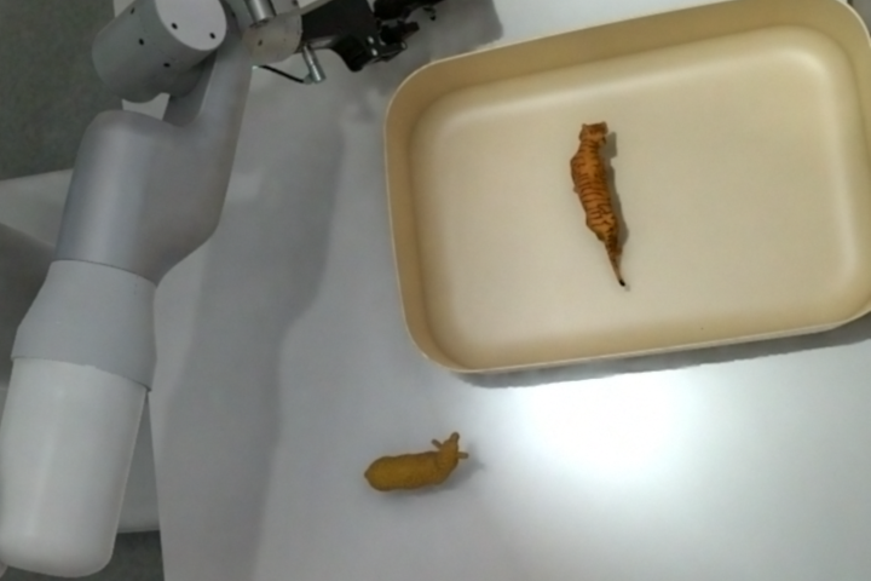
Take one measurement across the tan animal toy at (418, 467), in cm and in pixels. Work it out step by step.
Physical size ~ 8.1 cm
Opposite edges: (370, 484), (464, 452)
Apparent size = sqrt((464 - 370)**2 + (484 - 452)**2) = 99 px
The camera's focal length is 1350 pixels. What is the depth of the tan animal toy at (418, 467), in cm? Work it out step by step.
Depth = focal length * physical size / apparent size = 1350 * 8.1 / 99 = 110.5 cm
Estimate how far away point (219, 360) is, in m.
1.164
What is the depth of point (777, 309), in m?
1.015
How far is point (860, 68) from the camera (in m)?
0.975
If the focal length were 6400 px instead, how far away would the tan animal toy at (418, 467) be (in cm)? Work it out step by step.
Depth = focal length * physical size / apparent size = 6400 * 8.1 / 99 = 523.6 cm
